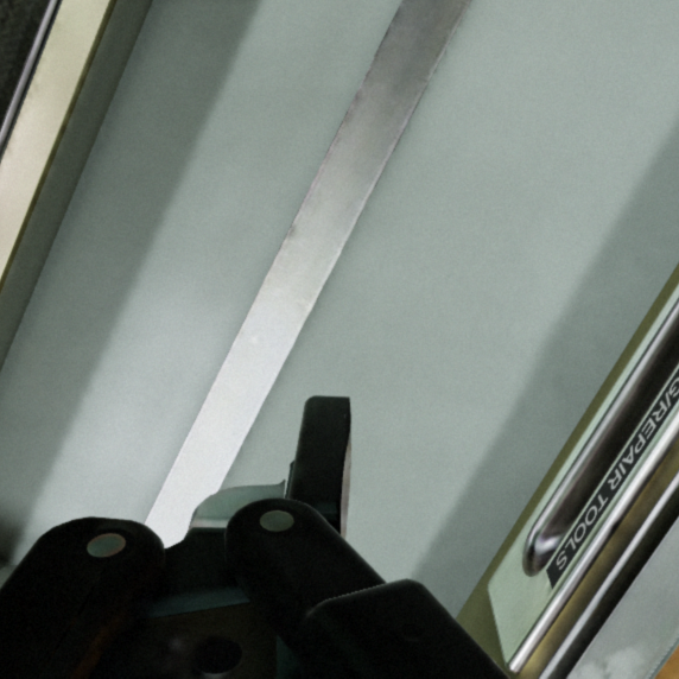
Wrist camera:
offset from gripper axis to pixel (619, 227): Right: 0.082 metres, then down: 0.033 metres.
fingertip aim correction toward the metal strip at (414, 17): Left: 0.011 metres, then up: 0.058 metres.
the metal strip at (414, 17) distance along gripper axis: 0.278 metres.
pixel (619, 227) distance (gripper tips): 0.297 metres.
